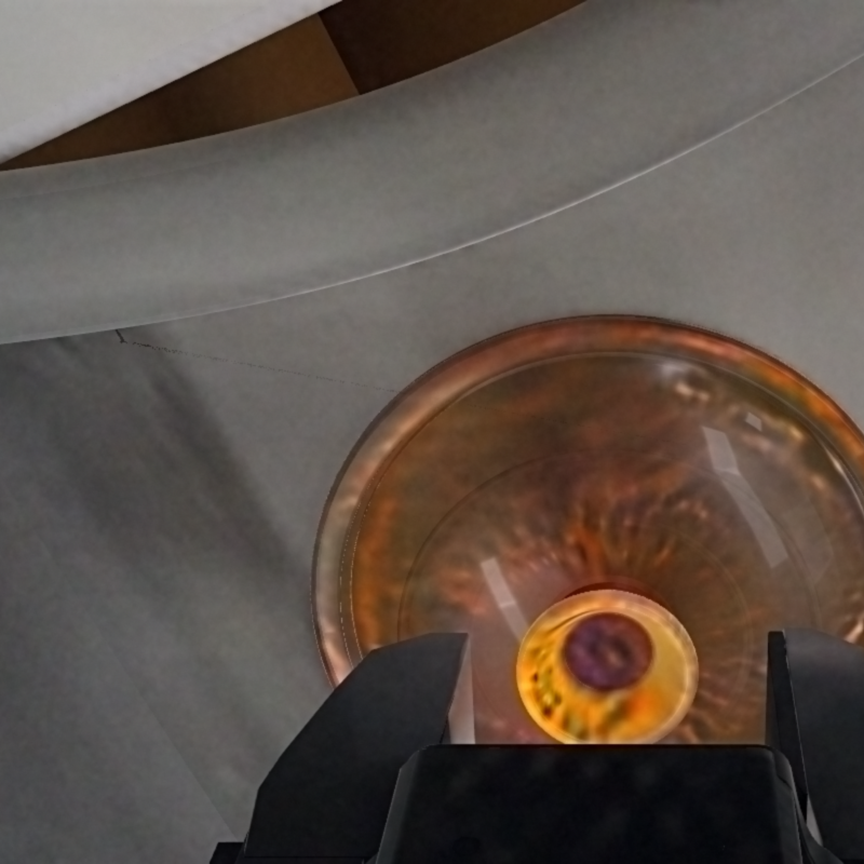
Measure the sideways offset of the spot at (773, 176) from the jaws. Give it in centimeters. For the spot at (773, 176): 1.9 centimetres to the right.
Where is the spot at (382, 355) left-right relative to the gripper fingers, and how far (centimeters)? Approximately 3.1 centimetres to the left.
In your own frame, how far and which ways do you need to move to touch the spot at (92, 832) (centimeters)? Approximately 6.8 centimetres to the left, 2.4 centimetres down and 1.1 centimetres forward.
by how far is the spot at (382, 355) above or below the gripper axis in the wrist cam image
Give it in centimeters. Looks like 3.2 centimetres up.
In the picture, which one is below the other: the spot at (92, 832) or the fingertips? In the picture, the spot at (92, 832) is below the fingertips.
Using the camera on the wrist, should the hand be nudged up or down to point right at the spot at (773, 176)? Shift up.
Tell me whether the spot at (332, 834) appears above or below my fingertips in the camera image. The spot at (332, 834) appears below the fingertips in the camera image.
